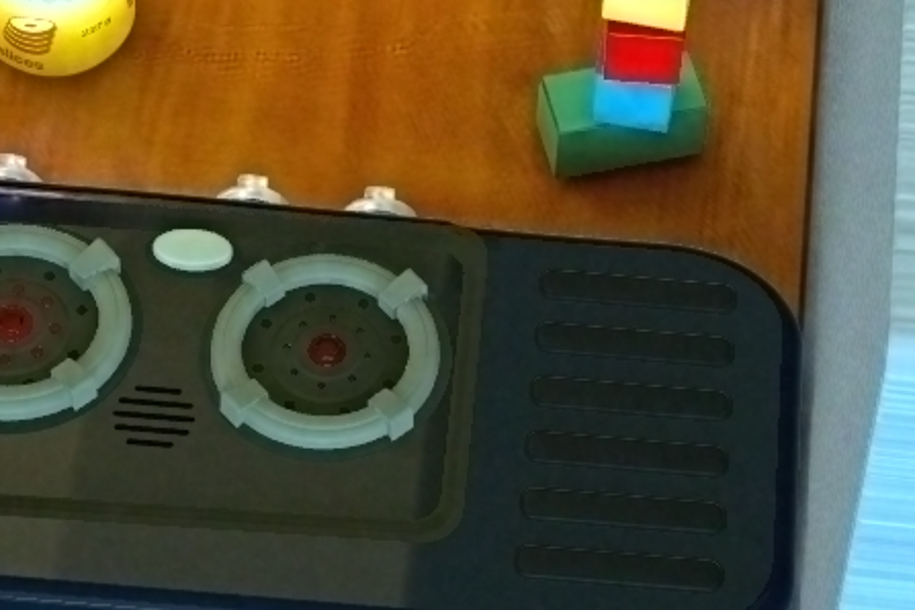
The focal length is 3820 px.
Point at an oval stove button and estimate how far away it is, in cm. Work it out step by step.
Location: (175, 254)
Opposite edges: (154, 249), (232, 249)
Size in the image = 232 - 154 = 78 px
Real size: about 2.9 cm
Distance = focal length * real size / size in the image = 3820 * 2.9 / 78 = 142.0 cm
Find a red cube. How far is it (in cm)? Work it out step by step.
Location: (621, 52)
Opposite edges: (604, 49), (681, 57)
Size in the image = sqrt((681 - 604)^2 + (57 - 49)^2) = 77 px
Real size: about 2.9 cm
Distance = focal length * real size / size in the image = 3820 * 2.9 / 77 = 143.9 cm
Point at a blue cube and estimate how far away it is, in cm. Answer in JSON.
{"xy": [656, 113], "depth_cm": 145.6}
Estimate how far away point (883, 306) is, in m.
1.094
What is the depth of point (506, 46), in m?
1.524
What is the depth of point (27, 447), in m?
1.340
